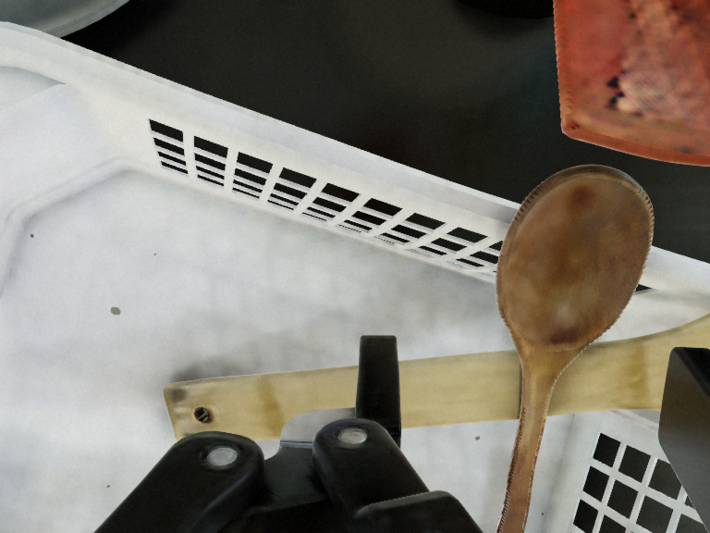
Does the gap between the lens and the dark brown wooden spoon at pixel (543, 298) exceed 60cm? no
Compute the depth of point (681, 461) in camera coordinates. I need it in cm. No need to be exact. 15cm
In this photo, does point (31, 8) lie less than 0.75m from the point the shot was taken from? yes
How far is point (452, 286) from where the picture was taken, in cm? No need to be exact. 35cm
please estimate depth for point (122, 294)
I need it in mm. 332mm
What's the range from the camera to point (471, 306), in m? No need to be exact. 0.35m
